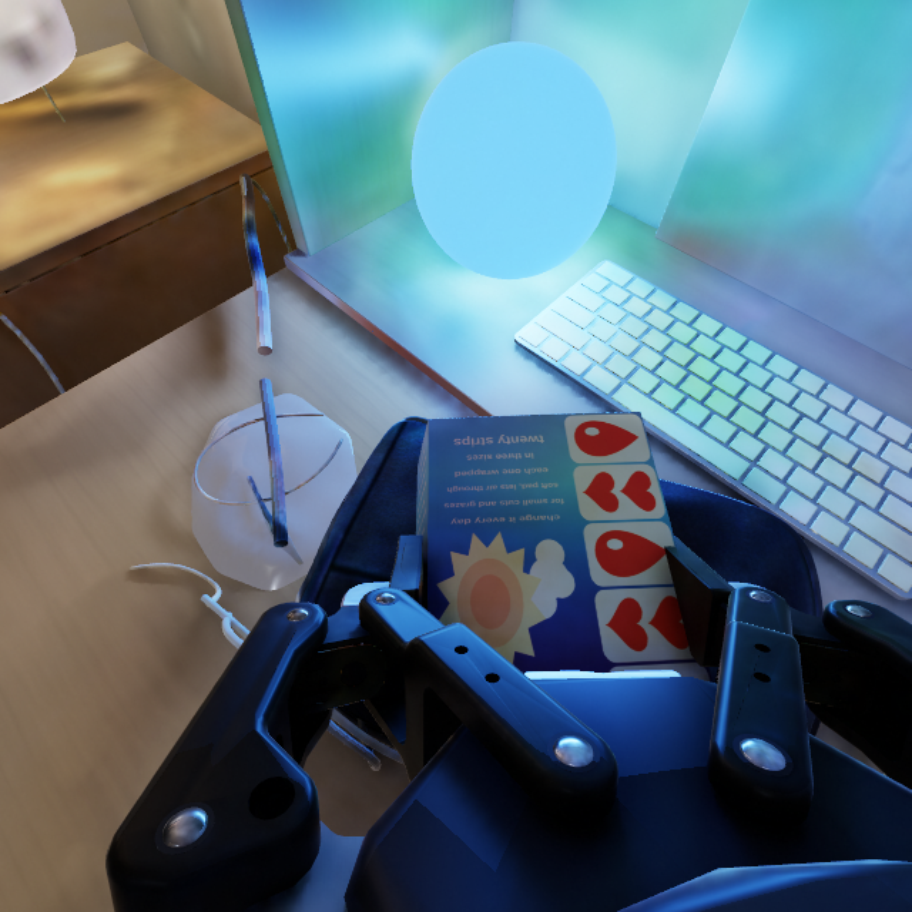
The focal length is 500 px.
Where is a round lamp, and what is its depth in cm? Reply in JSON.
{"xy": [515, 151], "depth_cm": 29.4}
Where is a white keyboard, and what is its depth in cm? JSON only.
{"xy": [794, 415], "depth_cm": 32.8}
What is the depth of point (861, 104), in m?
0.297
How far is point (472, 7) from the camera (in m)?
0.386
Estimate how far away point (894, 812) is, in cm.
6.7
